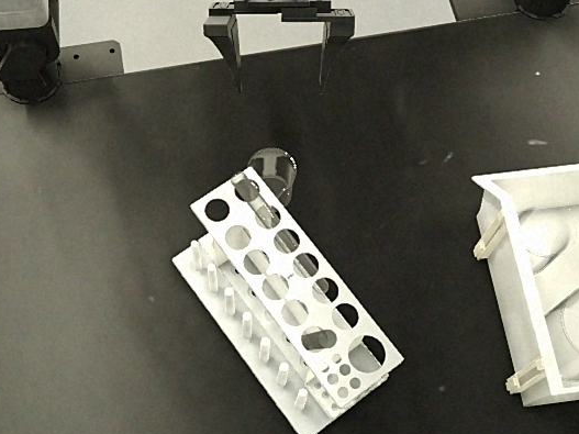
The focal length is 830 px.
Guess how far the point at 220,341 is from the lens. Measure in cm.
The distance between the lens and the point at 220,341 is 79.7 centimeters.
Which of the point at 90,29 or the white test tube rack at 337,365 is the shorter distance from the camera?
Between the point at 90,29 and the white test tube rack at 337,365, the one that comes first in depth is the white test tube rack at 337,365.
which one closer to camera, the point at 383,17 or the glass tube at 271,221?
Between the point at 383,17 and the glass tube at 271,221, the one more in the foreground is the glass tube at 271,221.
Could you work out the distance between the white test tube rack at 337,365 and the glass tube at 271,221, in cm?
The real-world distance between the white test tube rack at 337,365 and the glass tube at 271,221 is approximately 13.8 centimeters.
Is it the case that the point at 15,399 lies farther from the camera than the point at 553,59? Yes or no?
no
